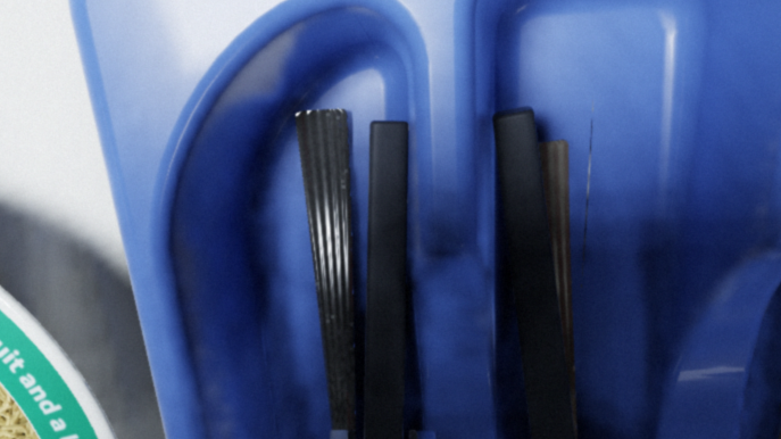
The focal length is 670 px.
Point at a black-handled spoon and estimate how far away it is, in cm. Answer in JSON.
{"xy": [540, 307], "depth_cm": 16.8}
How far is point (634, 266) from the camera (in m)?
0.18
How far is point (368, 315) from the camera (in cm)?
18.5
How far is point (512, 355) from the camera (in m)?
0.20
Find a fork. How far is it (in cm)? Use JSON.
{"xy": [383, 286], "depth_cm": 18.2}
